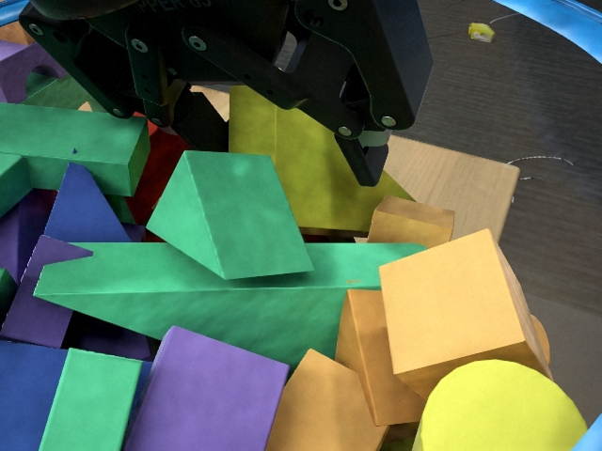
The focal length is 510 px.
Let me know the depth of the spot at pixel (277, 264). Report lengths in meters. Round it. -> 0.18
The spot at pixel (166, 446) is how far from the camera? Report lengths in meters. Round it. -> 0.14
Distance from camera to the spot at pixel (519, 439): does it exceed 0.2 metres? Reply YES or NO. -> NO
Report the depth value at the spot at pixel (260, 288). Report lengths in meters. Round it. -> 0.18
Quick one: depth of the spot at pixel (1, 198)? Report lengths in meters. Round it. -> 0.21
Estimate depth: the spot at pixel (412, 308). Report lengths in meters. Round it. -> 0.15
